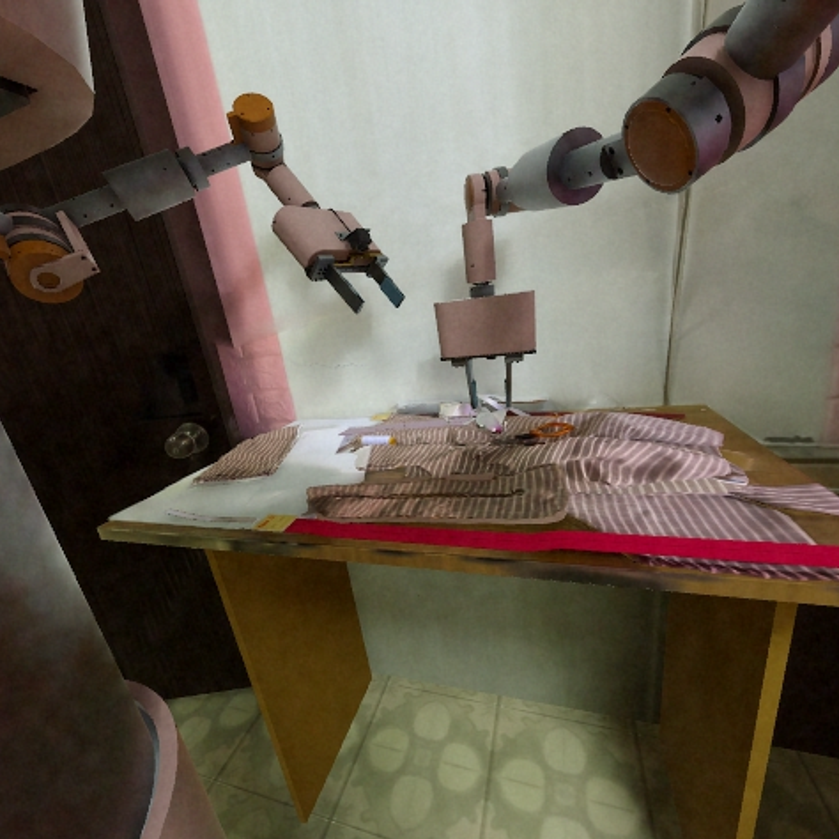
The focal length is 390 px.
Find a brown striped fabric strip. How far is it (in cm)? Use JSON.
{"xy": [489, 498], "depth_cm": 44.2}
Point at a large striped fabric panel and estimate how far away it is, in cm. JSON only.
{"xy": [634, 484], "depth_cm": 40.1}
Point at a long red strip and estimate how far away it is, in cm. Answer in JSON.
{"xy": [452, 537], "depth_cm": 38.3}
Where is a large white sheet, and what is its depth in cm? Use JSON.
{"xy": [300, 464], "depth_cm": 62.2}
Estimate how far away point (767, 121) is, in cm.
23.1
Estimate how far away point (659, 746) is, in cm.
85.4
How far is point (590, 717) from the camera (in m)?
0.927
